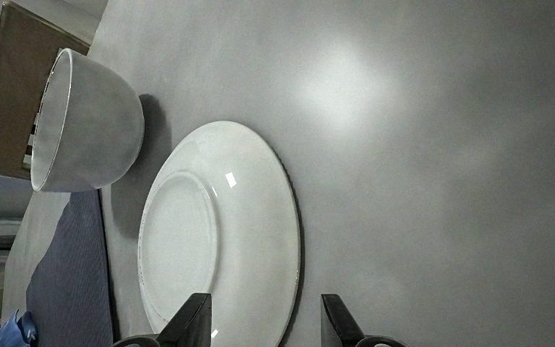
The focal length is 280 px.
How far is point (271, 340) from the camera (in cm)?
15.7
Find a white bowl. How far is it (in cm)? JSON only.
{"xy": [97, 138], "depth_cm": 26.0}
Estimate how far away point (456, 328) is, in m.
0.108
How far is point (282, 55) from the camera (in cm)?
19.1
